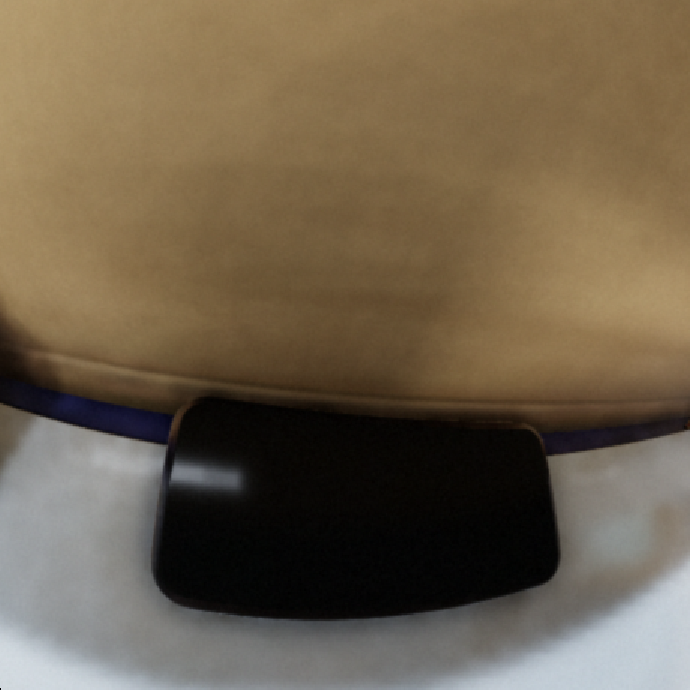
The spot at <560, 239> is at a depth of 2.5 inches.
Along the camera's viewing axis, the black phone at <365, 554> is 4.0 inches out.
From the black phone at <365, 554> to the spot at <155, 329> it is 3.7 inches.
